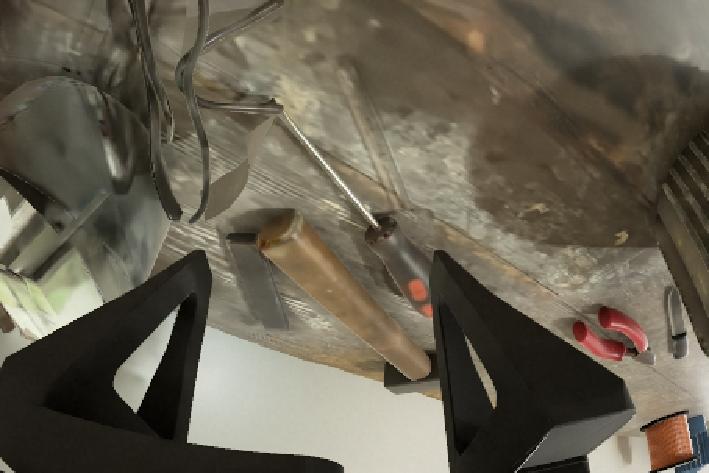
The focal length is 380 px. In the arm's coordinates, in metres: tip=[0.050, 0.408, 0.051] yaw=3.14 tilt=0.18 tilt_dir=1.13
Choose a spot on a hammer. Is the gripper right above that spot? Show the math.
Hammer: pixel (309, 267)
Spot straight below the gripper: (346, 109)
Offset right in the image: about -0.024 m
Offset up in the image: about -0.103 m
Image right, in the arm's axes = (cos(yaw), sin(yaw)) = (cos(3.14), sin(3.14)) = (-1.000, 0.002)
Image up, in the arm's axes = (-sin(yaw), cos(yaw)) = (-0.002, -1.000)
Move = offset right * image right + offset up * image up = -0.024 * (-1.000, 0.002) + (-0.103) * (-0.002, -1.000) = (0.024, 0.103) m
Goal = tip + move = (0.050, 0.408) + (0.024, 0.103) = (0.074, 0.511) m
Distance to move = sqrt(0.024^2 + 0.103^2) = 0.106 m
Lined up (within 0.02 m)? 0.106 >= 0.02, so no
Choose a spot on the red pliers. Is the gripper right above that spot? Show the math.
Red pliers: pixel (609, 319)
Spot straight below the gripper: (346, 109)
Offset right in the image: about 0.252 m
Offset up in the image: about -0.183 m
Image right, in the arm's axes = (cos(yaw), sin(yaw)) = (cos(3.14), sin(3.14)) = (-1.000, 0.002)
Image up, in the arm's axes = (-sin(yaw), cos(yaw)) = (-0.002, -1.000)
Move = offset right * image right + offset up * image up = 0.252 * (-1.000, 0.002) + (-0.183) * (-0.002, -1.000) = (-0.252, 0.184) m
Goal = tip + move = (0.050, 0.408) + (-0.252, 0.184) = (-0.202, 0.592) m
Distance to move = sqrt((-0.252)^2 + 0.184^2) = 0.312 m
Lined up (within 0.02 m)? 0.312 >= 0.02, so no
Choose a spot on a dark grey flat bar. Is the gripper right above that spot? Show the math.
Dark grey flat bar: pixel (242, 242)
Spot straight below the gripper: (346, 109)
Offset right in the image: about -0.075 m
Offset up in the image: about -0.100 m
Image right, in the arm's axes = (cos(yaw), sin(yaw)) = (cos(3.14), sin(3.14)) = (-1.000, 0.002)
Image up, in the arm's axes = (-sin(yaw), cos(yaw)) = (-0.002, -1.000)
Move = offset right * image right + offset up * image up = -0.075 * (-1.000, 0.002) + (-0.100) * (-0.002, -1.000) = (0.075, 0.100) m
Goal = tip + move = (0.050, 0.408) + (0.075, 0.100) = (0.125, 0.508) m
Distance to move = sqrt(0.075^2 + 0.100^2) = 0.125 m
Lined up (within 0.02 m)? 0.125 >= 0.02, so no
